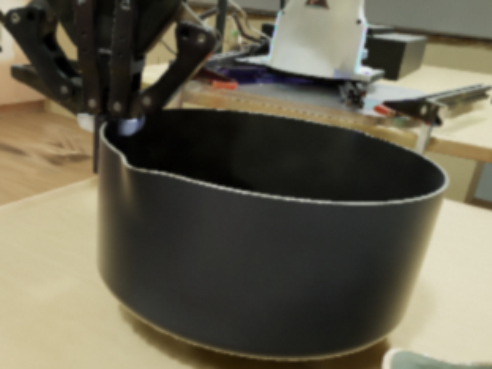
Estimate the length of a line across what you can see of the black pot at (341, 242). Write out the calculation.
Physical size ~ 17.6 cm
Opposite edges: (96, 208), (424, 262)
Size in pixels = sqrt((424 - 96)**2 + (262 - 208)**2) = 332 px
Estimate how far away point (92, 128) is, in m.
0.339
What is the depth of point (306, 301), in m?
0.259
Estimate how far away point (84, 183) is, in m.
0.569
